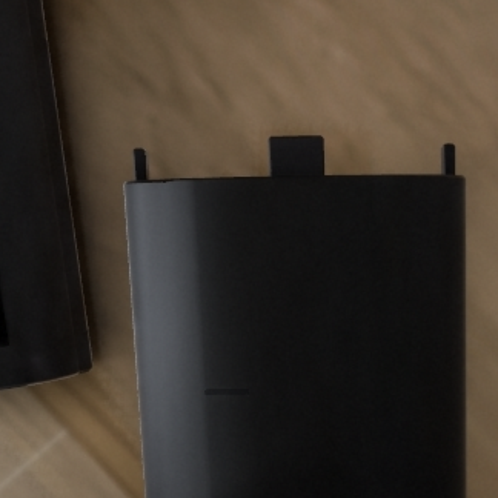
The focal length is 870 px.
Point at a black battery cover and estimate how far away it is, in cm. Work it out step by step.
Location: (292, 286)
Endpoints: (141, 449), (467, 446)
Size in the image = sqrt((467 - 141)^2 + (449 - 446)^2) = 326 px
Physical size ≈ 3.9 cm
Distance = focal length * physical size / size in the image = 870 * 3.9 / 326 = 10.4 cm
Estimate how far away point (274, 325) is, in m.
0.096
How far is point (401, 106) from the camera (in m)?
0.149
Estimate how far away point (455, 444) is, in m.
0.106
